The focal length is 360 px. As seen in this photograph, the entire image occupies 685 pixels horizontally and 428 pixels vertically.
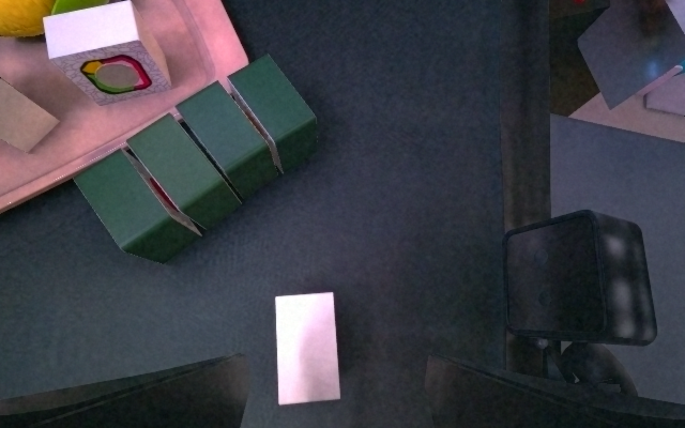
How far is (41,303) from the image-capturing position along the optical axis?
16.2 cm

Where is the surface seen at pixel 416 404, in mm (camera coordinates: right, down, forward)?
(33, 84, 160)

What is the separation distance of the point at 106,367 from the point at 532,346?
0.191m

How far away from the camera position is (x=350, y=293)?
6.72 inches

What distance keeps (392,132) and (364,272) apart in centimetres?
7.6

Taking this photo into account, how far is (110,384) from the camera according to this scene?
50 mm

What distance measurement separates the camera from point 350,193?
183mm

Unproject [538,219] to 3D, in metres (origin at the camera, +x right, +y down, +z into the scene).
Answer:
(0.101, 0.003, 0.186)

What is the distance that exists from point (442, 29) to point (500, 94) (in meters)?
0.051

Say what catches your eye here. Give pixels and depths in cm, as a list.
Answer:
- dark green box [116,185]: 13.9 cm
- green block [253,163]: 15.0 cm
- white block [103,44]: 15.2 cm

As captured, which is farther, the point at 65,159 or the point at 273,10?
the point at 273,10

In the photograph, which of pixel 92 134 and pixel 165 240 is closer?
pixel 165 240

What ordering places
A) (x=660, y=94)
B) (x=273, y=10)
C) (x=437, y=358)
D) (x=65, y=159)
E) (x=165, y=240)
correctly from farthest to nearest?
(x=660, y=94) > (x=273, y=10) > (x=65, y=159) > (x=165, y=240) > (x=437, y=358)

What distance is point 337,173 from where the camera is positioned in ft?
0.607

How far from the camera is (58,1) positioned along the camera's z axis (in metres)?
0.168

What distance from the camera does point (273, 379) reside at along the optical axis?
160 mm

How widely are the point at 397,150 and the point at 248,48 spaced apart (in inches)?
3.92

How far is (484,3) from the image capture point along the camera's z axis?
0.713ft
